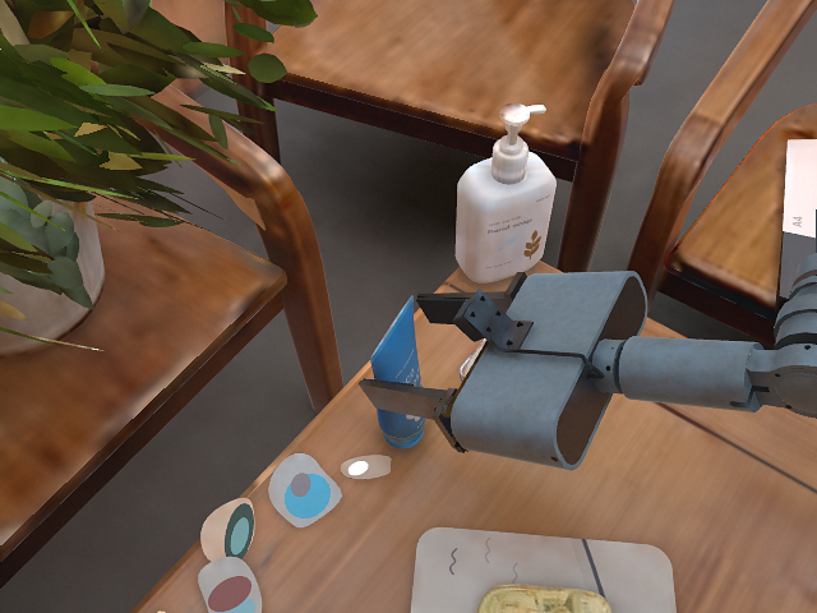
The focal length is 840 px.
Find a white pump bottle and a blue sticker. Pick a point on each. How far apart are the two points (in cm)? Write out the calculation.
White pump bottle: pixel (487, 225), depth ≈ 80.4 cm
Blue sticker: pixel (312, 489), depth ≈ 74.3 cm
Offset across the image ≈ 28.7 cm
Depth offset = 80.4 − 74.3 = 6.1 cm
Distance = √(offset across the image² + depth offset²) = √(28.7² + 6.1²) = 29.3 cm
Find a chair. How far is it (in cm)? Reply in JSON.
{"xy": [728, 244], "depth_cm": 112.6}
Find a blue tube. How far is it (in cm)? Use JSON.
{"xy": [391, 353], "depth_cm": 66.4}
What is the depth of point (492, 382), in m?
0.574
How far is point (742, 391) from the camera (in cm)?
49.1
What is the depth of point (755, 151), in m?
1.235
